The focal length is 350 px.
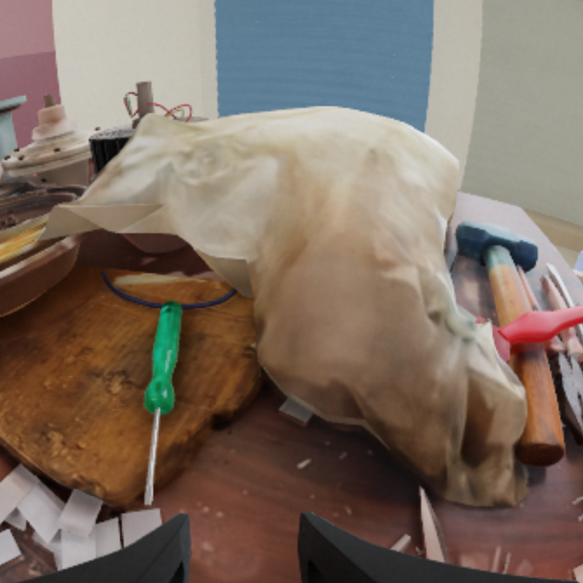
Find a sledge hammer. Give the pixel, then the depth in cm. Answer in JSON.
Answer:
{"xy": [505, 246], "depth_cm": 32.3}

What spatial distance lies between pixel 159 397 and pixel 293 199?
0.130 metres

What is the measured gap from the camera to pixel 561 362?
0.214 meters

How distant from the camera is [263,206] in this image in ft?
0.676

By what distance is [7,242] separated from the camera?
0.165 metres

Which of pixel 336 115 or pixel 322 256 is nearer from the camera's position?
pixel 322 256

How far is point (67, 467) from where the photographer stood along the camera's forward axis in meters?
0.131

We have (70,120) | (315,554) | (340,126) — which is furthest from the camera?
(70,120)

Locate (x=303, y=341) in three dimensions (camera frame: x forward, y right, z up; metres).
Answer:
(0.180, 0.006, -0.026)

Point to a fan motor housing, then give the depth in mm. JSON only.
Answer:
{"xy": [6, 274], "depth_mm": 151}

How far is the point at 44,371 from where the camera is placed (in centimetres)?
17.7

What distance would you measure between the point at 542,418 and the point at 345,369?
12.6 centimetres

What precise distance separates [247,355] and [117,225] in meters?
0.116

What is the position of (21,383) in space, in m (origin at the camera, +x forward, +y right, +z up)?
(0.165, -0.163, -0.059)

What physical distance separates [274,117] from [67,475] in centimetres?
26.1

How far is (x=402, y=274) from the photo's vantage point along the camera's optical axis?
0.157 m

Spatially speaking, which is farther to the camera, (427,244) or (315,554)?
(427,244)

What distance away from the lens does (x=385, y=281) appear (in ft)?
0.523

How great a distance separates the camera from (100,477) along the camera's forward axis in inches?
5.19

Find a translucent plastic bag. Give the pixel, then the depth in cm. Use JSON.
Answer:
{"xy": [336, 270], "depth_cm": 17.1}
